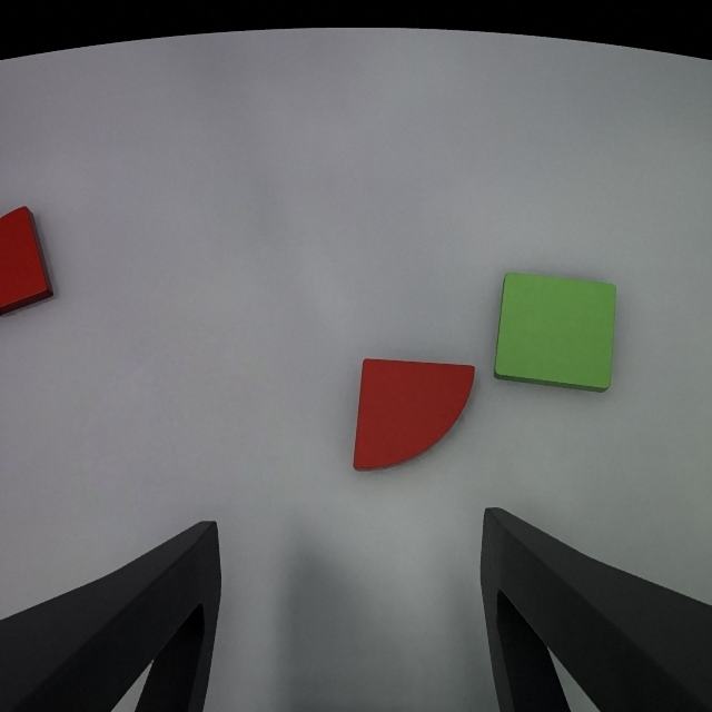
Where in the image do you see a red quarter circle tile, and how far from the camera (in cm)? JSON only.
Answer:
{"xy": [396, 419], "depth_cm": 16.7}

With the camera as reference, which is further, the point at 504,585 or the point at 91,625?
the point at 504,585

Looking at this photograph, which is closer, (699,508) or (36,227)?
(699,508)

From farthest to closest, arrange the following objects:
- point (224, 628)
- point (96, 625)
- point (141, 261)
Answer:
point (141, 261) > point (224, 628) > point (96, 625)

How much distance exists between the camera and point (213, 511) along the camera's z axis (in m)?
0.168

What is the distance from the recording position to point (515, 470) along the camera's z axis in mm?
166

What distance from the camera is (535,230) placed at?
0.602 feet

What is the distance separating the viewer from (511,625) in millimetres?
115

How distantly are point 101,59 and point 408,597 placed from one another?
0.530ft

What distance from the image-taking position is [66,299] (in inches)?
7.36

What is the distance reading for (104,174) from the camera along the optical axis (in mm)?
198

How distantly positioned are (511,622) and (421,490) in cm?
5.2

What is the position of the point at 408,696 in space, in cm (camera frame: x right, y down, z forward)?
(1.1, 6.8, 15.3)

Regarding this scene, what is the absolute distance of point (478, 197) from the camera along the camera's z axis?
7.38 inches

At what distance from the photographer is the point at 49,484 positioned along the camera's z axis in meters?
0.173

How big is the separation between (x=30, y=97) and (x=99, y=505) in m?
0.114

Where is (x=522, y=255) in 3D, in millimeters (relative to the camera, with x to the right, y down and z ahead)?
(39, -24, 182)

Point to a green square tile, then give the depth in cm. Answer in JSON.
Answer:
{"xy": [530, 333], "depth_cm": 17.1}

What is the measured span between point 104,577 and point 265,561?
72mm
